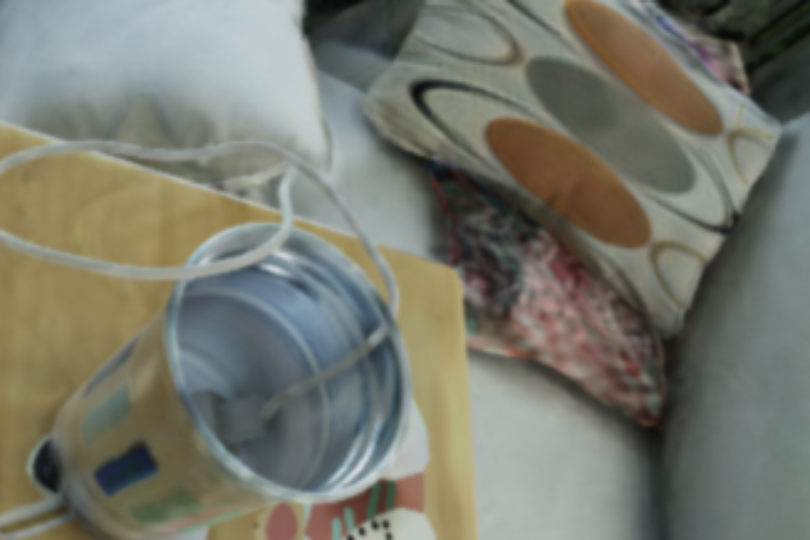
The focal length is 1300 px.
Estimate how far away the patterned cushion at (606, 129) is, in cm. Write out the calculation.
Physical size ≈ 45.4 cm
Edge pixels: (424, 0), (735, 222)
Apparent size = √((735 - 424)² + (222 - 0)²) = 382 px
Distance = focal length · physical size / apparent size = 1300 · 45.4 / 382 = 154.5 cm
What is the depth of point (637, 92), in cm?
146.6
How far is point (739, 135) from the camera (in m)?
1.53
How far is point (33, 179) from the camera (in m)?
0.54
